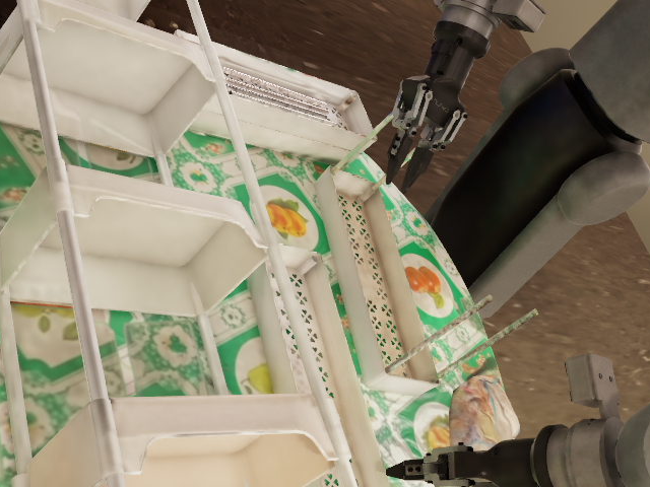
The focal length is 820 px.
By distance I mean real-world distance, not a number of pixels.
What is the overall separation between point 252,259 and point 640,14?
680 millimetres

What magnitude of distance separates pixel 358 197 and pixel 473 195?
9.96 inches

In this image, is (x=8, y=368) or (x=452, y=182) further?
(x=452, y=182)

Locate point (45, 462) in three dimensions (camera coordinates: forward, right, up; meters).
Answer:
(0.632, -0.216, -0.169)

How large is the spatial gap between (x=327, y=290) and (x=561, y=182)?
0.472m

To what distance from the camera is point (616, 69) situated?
116.2 centimetres

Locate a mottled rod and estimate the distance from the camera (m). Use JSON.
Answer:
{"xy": [500, 336], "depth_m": 0.979}

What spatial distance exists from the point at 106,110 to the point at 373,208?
42.9 centimetres

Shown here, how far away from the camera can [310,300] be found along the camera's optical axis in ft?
3.381

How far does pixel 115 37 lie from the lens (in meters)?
0.900

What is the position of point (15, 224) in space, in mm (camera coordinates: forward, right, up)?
(735, -277, 17)

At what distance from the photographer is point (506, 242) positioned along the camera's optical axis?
140.7 cm

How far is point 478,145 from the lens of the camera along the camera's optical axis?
4.717 feet

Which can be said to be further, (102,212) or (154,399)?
(102,212)

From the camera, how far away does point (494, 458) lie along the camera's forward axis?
2.521ft

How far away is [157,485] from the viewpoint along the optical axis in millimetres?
734

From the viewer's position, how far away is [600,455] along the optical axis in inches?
26.97

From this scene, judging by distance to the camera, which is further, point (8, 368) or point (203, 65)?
point (203, 65)
